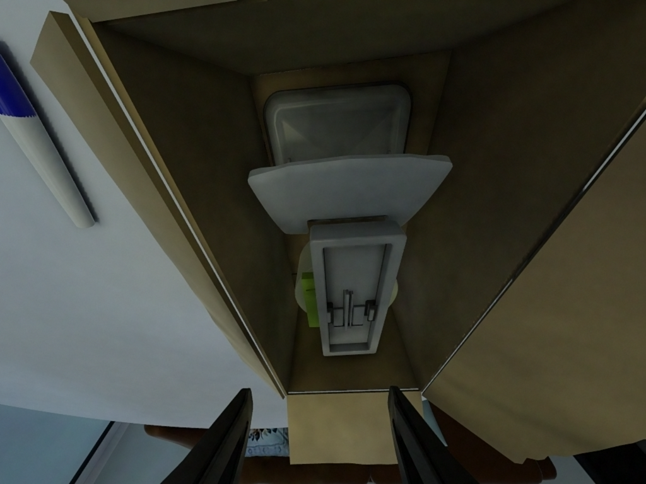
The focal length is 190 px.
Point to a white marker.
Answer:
(67, 193)

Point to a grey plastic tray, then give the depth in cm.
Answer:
[363,256], 13.1 cm

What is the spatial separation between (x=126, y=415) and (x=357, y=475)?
124.2cm

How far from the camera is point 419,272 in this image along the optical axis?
171 millimetres

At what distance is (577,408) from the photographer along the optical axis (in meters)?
0.094

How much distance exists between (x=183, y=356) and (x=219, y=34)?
20.05 inches

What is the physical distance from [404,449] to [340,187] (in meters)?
0.116

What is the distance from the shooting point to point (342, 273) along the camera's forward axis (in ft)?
0.464

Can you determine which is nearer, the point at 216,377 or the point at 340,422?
the point at 340,422

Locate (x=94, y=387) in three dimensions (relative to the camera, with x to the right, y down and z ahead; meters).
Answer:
(-0.601, 0.385, 0.498)

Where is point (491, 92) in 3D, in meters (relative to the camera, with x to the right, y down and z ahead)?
(0.080, -0.071, 0.090)

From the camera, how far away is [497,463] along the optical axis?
3.504ft

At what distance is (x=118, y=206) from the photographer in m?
0.185

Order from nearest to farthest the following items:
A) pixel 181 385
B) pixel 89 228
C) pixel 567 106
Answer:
pixel 567 106, pixel 89 228, pixel 181 385

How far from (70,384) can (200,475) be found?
0.796 metres

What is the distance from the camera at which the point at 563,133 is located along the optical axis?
2.51 inches

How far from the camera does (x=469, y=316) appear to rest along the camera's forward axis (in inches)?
4.37

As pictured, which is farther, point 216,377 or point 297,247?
point 216,377

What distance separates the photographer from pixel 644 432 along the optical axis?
0.081 m
